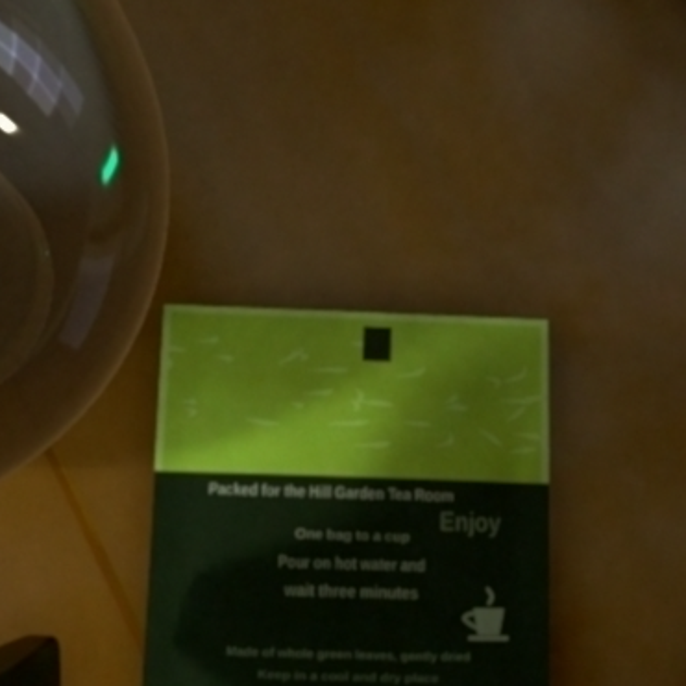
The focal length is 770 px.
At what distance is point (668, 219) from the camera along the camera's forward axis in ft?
0.462

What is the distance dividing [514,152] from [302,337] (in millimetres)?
52

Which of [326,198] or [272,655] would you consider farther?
[326,198]

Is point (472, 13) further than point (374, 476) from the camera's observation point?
Yes

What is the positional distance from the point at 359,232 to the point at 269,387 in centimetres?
3.2

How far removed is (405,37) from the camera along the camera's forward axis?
14.6cm

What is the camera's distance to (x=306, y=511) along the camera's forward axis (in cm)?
12.1

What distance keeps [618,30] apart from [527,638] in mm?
110

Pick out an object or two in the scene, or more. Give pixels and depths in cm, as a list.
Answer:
- green packet [344,487]: 12.2 cm

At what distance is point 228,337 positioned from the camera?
0.421ft

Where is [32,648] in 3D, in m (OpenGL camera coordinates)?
(-0.039, -0.038, -0.092)

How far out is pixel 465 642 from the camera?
0.388 ft

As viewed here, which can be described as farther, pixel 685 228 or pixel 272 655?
pixel 685 228

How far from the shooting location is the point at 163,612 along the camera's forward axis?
0.388 feet

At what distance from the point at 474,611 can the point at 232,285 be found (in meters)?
0.067

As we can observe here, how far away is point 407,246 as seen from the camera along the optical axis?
5.40 inches

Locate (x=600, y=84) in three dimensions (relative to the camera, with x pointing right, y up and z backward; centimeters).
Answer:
(4.7, 4.7, -14.6)

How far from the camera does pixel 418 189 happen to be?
14.0 centimetres
